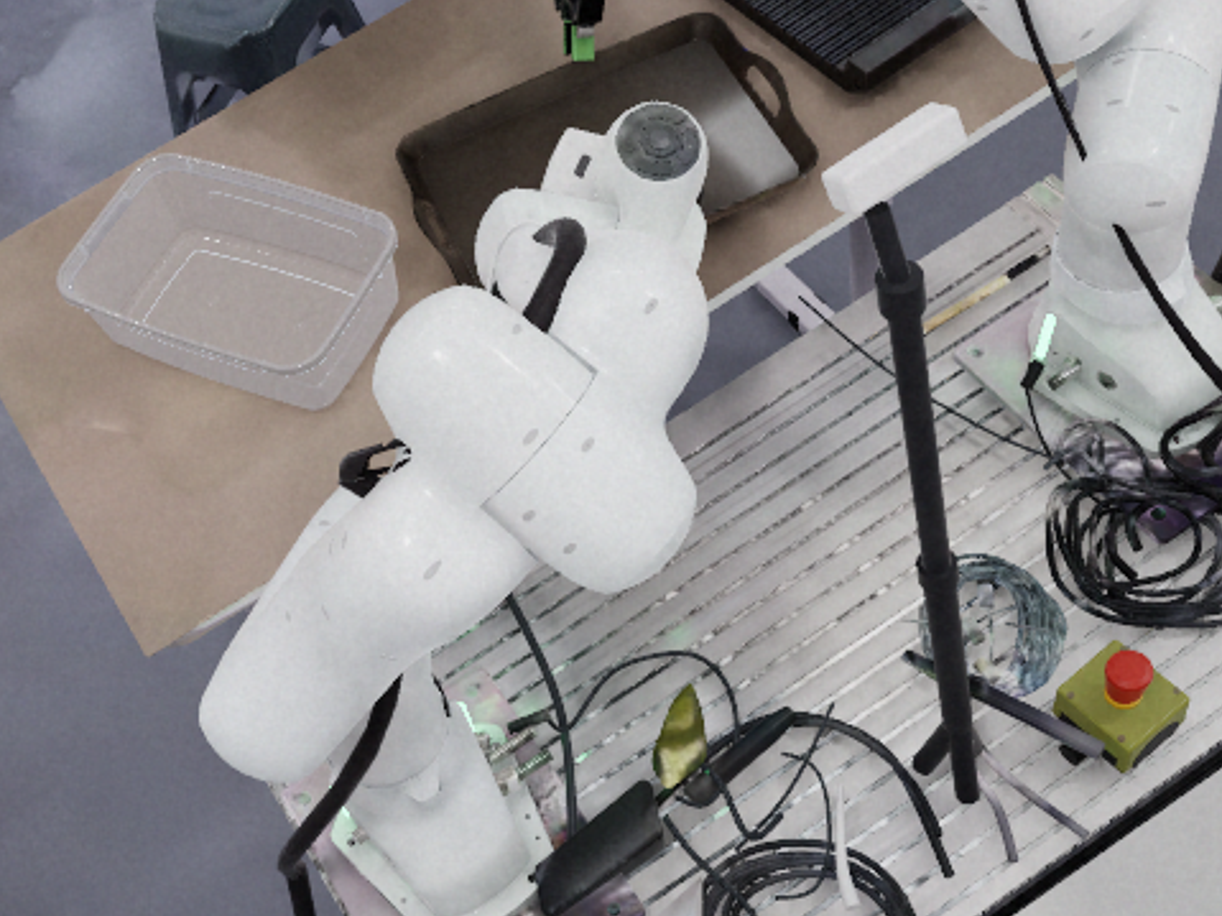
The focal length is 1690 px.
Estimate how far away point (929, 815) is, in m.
1.470
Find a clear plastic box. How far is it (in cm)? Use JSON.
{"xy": [246, 304], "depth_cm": 180.0}
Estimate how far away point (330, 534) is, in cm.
112.1
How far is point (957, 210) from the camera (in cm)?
278.5
